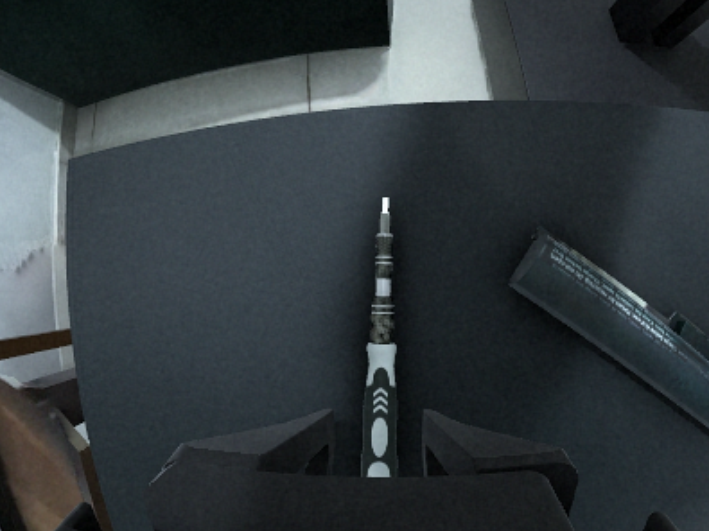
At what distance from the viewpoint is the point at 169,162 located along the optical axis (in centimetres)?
19.4

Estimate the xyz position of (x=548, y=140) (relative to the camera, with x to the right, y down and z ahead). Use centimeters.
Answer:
(8.9, -5.8, 18.0)

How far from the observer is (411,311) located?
183mm

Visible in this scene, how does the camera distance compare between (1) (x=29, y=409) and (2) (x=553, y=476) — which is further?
(1) (x=29, y=409)

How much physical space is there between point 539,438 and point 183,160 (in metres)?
0.213

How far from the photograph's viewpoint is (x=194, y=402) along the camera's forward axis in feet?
0.623

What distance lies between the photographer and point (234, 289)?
0.621 feet

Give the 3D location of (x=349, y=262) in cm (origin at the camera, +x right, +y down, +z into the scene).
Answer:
(-0.2, -0.1, 18.5)

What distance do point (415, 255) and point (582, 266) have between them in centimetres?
7.1

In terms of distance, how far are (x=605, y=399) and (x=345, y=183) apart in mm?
159

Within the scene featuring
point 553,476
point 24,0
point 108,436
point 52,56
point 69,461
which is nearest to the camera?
point 553,476

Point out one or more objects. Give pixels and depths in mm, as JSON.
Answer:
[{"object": "black laptop battery", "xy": [595, 300], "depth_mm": 156}]

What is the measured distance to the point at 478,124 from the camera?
182 millimetres

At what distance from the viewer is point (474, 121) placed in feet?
0.599

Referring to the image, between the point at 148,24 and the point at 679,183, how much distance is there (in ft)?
2.944

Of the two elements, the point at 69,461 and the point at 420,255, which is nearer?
the point at 420,255

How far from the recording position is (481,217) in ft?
0.595

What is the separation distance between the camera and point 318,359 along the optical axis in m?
0.185
